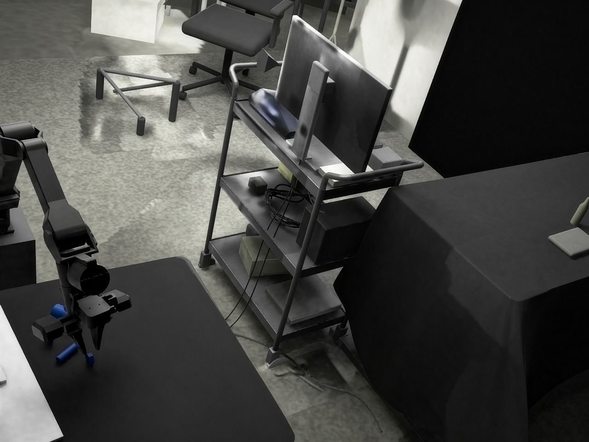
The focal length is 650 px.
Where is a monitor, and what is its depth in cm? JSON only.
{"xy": [314, 84], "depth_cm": 201.8}
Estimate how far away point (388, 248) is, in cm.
227.8
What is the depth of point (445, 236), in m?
2.08
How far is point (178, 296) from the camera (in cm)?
154.9
